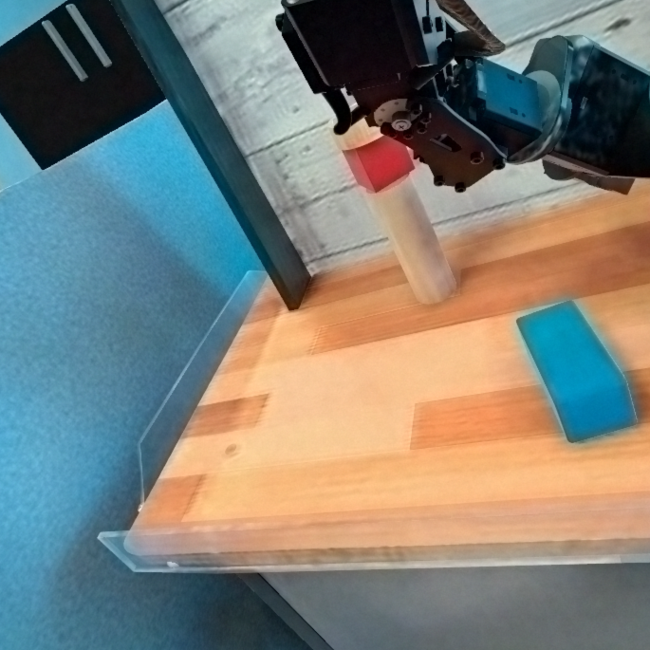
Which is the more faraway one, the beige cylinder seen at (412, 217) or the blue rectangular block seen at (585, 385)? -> beige cylinder
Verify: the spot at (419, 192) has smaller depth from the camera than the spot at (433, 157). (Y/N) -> N
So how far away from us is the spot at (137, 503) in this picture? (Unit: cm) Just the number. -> 40.7
